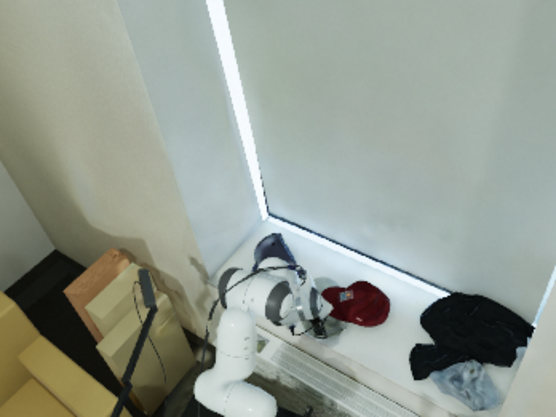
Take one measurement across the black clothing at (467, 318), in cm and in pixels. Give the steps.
Actual size ≈ 24.3 cm
Endpoints: (464, 294), (474, 359)
Apparent size = √((474 - 464)² + (359 - 294)²) = 66 px
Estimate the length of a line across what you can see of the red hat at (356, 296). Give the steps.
Actual size ≈ 18.3 cm
Endpoints: (350, 322), (361, 279)
Apparent size = √((361 - 350)² + (322 - 279)²) = 44 px
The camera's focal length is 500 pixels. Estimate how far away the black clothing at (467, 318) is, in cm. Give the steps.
Distance = focal length × actual size / apparent size = 500 × 24.3 / 66 = 184.1 cm
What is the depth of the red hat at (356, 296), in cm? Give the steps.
Distance = focal length × actual size / apparent size = 500 × 18.3 / 44 = 208.0 cm
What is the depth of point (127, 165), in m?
2.052
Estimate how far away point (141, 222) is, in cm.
234.6
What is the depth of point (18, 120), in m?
2.478
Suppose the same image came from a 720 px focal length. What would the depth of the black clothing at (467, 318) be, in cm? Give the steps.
Distance = focal length × actual size / apparent size = 720 × 24.3 / 66 = 265.1 cm
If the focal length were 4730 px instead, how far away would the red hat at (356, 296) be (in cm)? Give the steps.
Distance = focal length × actual size / apparent size = 4730 × 18.3 / 44 = 1967.2 cm
